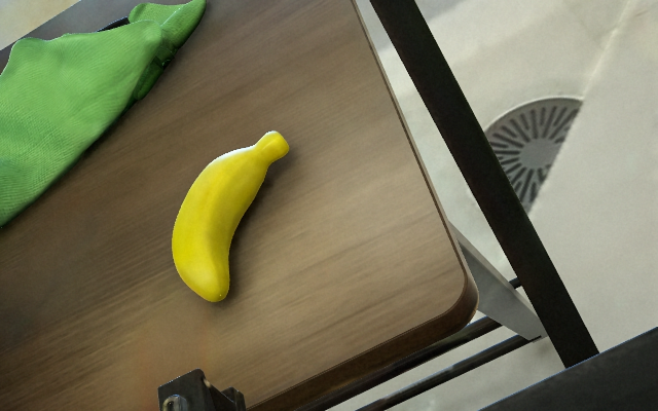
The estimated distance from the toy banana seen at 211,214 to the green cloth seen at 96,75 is 192 mm.
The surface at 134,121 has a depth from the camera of 564 mm.
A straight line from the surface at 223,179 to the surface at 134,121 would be 153 mm long.
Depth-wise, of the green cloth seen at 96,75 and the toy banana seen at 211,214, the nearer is the toy banana.
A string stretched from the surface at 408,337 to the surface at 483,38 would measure 1253 mm.
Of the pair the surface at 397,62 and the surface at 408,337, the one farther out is the surface at 397,62.
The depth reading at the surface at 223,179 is 437 mm.
